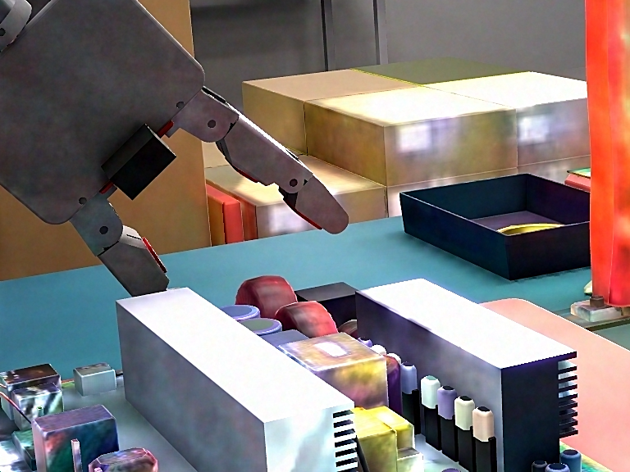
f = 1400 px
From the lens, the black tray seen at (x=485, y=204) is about 138 cm away.
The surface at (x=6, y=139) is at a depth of 88 cm.
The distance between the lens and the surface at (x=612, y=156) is 103 cm.
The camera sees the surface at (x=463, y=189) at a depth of 137 cm.
